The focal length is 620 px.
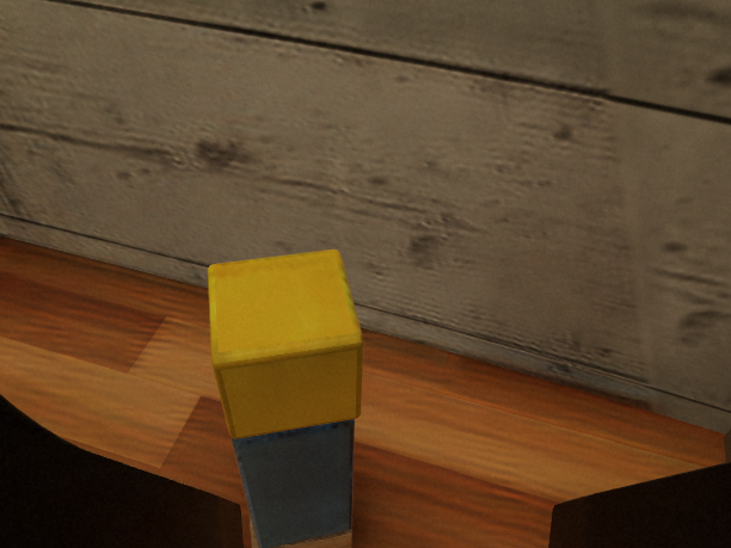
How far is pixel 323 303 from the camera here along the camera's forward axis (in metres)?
0.13

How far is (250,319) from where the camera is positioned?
12.4cm

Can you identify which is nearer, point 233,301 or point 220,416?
point 233,301

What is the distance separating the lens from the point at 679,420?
0.23 meters

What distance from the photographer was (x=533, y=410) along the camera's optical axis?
0.23 m

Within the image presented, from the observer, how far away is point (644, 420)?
0.751 feet

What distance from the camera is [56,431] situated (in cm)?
22.0

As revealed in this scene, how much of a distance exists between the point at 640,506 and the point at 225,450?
0.17 m

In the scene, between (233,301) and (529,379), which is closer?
(233,301)

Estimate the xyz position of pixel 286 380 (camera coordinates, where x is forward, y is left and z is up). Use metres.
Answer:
(0.125, 0.016, -0.022)

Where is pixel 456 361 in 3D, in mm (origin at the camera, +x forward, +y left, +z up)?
(245, -36, -35)

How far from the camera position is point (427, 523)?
0.20m

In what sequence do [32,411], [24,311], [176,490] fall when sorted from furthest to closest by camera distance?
[24,311] > [32,411] > [176,490]

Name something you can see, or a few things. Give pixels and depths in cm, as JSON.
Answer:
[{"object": "yellow cube", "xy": [294, 388], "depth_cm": 12.7}, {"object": "blue rectangular block", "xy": [288, 485], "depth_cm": 15.5}]

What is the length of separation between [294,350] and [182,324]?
0.15 m

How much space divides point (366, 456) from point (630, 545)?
0.14m

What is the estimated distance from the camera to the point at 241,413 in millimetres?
130

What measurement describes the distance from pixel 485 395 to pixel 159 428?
121 millimetres
